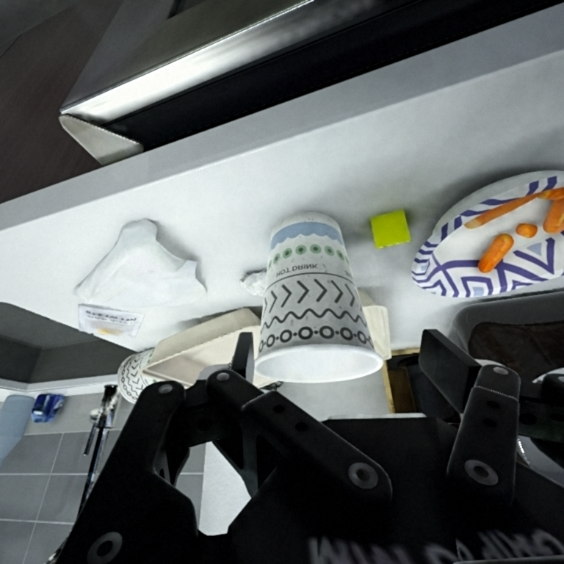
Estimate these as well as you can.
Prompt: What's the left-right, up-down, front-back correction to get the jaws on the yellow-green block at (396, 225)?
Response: To bring the fingertips to the yellow-green block at (396, 225), the gripper must move 0.063 m right, 0.053 m up and 0.084 m forward.

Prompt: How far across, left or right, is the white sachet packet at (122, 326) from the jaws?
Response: The side offset from the fingertips to the white sachet packet at (122, 326) works out to 0.251 m left.

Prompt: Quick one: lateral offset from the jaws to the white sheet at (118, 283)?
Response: The sideways correction needed to align the end effector with the white sheet at (118, 283) is 0.176 m left.

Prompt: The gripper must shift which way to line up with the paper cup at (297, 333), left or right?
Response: The paper cup at (297, 333) lies to the gripper's left.

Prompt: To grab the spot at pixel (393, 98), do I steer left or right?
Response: The spot at pixel (393, 98) lies to the gripper's right.

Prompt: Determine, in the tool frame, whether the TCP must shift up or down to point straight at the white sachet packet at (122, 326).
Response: In the gripper's frame, the vertical direction toward the white sachet packet at (122, 326) is down.

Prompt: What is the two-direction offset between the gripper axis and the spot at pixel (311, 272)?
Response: Lining the jaws up with the spot at pixel (311, 272) requires a translation of 0.007 m left and 0.025 m up.

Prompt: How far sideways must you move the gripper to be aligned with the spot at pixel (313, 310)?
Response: Measured left/right from the fingertips, the spot at pixel (313, 310) sits 0.008 m left.

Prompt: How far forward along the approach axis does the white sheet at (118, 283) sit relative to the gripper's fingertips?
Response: The white sheet at (118, 283) lies ahead of the gripper tips, along the gripper axis, by 0.120 m.

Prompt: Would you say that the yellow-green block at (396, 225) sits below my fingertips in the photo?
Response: No.

